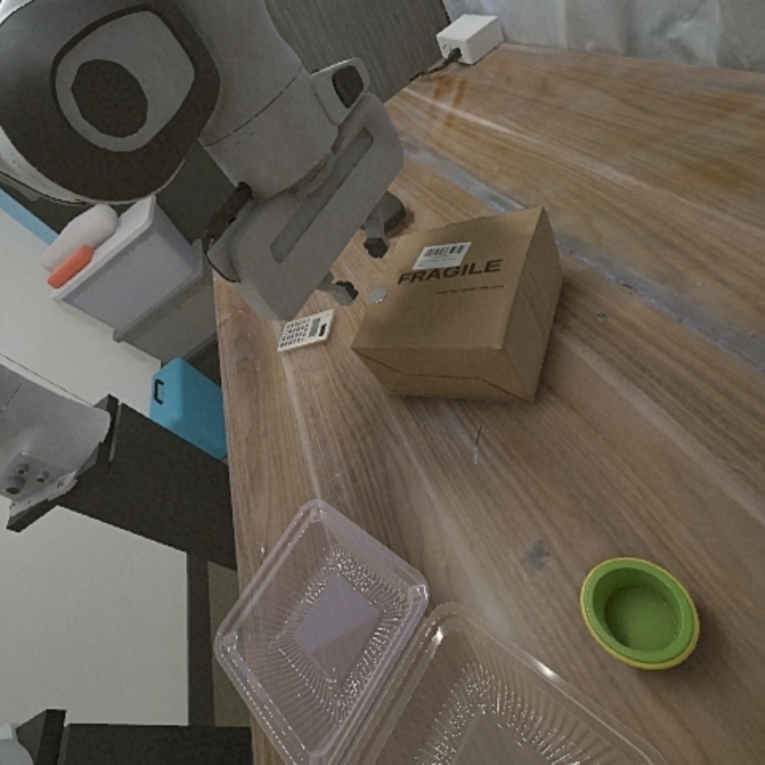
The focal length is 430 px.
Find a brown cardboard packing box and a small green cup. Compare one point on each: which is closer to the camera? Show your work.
Brown cardboard packing box: pixel (435, 327), depth ≈ 36.6 cm
Small green cup: pixel (663, 631), depth ≈ 25.1 cm
Depths: 25.1 < 36.6
Closer: small green cup
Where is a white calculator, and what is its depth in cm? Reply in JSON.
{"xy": [324, 321], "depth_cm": 60.1}
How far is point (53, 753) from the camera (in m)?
0.426
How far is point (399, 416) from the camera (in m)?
0.448
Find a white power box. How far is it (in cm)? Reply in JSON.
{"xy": [480, 40], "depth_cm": 82.2}
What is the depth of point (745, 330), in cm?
32.5
